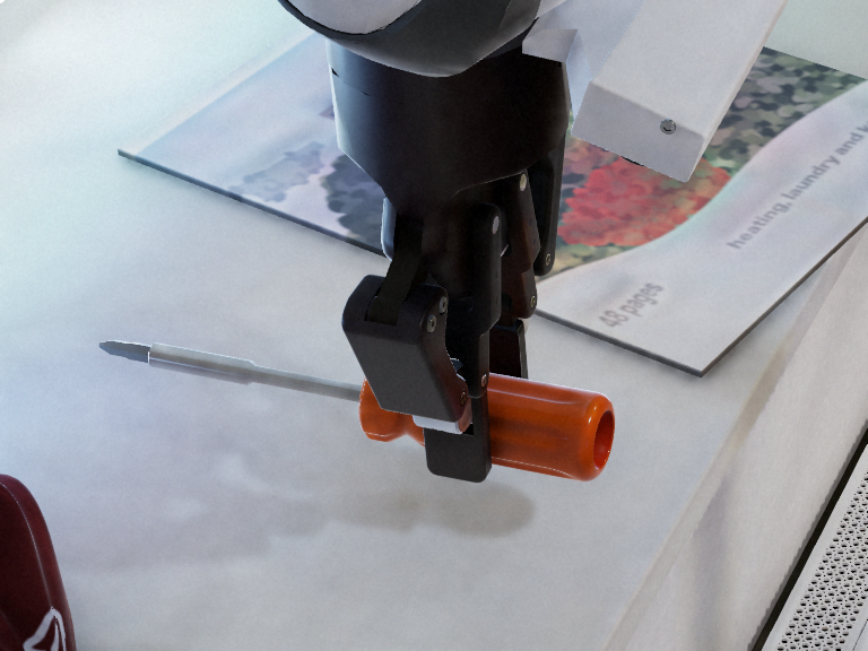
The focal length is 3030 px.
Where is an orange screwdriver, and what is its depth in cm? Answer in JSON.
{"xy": [550, 422], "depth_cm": 100.7}
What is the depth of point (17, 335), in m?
1.141
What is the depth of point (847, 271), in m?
1.283
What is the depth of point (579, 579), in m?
1.019
